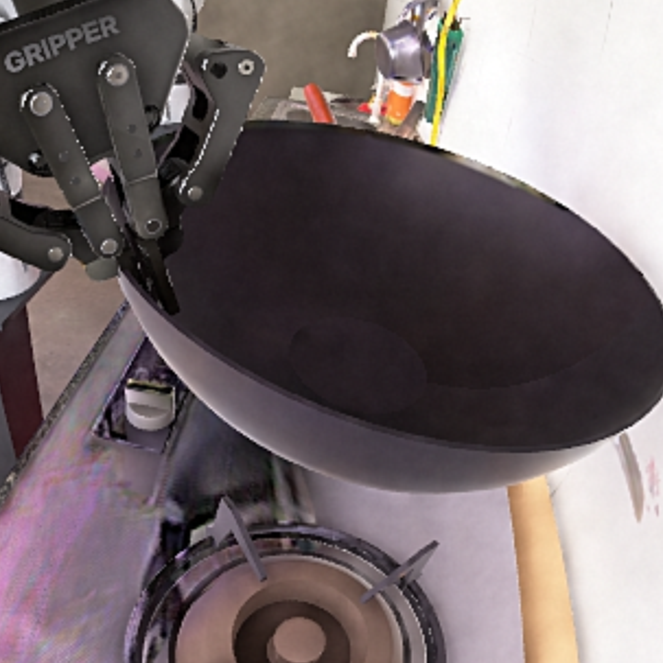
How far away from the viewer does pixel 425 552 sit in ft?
1.106

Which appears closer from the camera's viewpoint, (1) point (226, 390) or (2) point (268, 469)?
(1) point (226, 390)

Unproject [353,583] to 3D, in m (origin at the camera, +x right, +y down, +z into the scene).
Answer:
(0.021, 0.168, 0.345)

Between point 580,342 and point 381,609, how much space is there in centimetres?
20.8

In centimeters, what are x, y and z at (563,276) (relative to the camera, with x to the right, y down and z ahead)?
(16.2, -3.2, 35.8)

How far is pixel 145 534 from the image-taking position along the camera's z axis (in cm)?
37.6

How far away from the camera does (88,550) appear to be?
0.352 m

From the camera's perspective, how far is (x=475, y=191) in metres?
0.405

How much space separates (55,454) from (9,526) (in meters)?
0.080

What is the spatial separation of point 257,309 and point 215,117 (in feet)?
0.620

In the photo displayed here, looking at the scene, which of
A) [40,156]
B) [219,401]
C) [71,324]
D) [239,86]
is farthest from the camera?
[71,324]

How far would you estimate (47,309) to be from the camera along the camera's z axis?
1782mm

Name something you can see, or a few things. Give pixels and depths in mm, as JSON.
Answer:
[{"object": "black pan", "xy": [357, 349], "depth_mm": 351}]

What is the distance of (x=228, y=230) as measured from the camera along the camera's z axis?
1.188ft

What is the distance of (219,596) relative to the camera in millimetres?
319

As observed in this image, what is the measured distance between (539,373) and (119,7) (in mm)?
300

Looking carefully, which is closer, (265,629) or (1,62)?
(1,62)

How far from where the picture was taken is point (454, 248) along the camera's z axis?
1.345 feet
